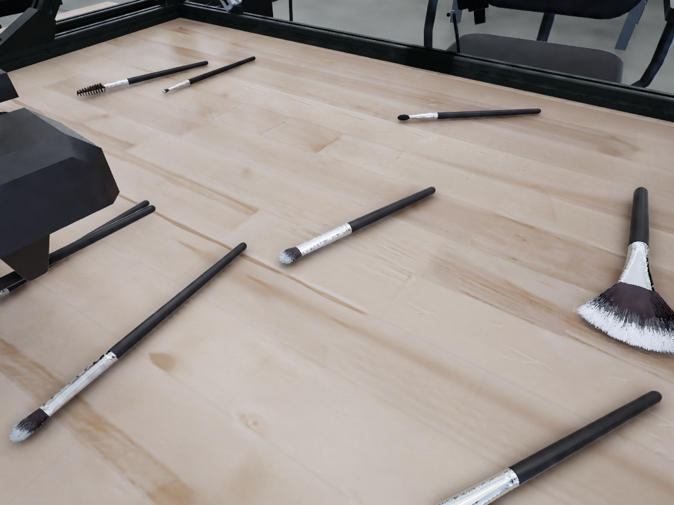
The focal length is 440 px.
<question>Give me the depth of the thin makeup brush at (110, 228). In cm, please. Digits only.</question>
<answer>26.4</answer>
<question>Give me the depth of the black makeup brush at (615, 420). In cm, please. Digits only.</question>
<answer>19.8</answer>
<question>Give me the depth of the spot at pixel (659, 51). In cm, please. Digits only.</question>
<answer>106.9</answer>
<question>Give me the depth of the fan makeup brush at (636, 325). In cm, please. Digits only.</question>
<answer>23.8</answer>
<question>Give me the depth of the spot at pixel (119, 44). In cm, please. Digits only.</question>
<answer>60.5</answer>
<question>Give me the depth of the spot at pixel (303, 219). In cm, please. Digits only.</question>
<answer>31.8</answer>
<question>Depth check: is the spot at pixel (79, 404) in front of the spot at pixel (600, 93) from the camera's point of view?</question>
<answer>Yes.</answer>
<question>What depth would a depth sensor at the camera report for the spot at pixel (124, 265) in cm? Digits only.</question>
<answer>28.4</answer>
